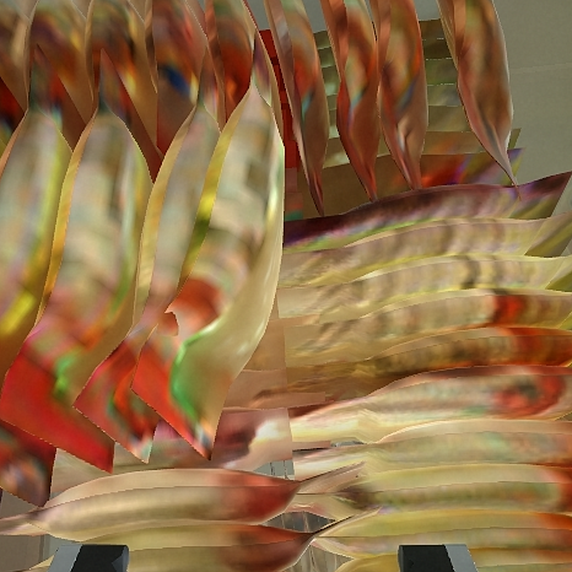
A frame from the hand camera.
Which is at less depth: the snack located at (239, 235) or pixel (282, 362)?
the snack located at (239, 235)
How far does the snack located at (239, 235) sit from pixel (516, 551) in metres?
0.120 meters
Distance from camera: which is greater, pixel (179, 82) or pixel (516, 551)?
pixel (179, 82)
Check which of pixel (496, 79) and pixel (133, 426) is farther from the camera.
pixel (496, 79)
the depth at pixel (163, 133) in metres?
0.217 meters
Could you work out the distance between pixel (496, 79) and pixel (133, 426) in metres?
0.183 meters
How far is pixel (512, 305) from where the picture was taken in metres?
0.219 meters
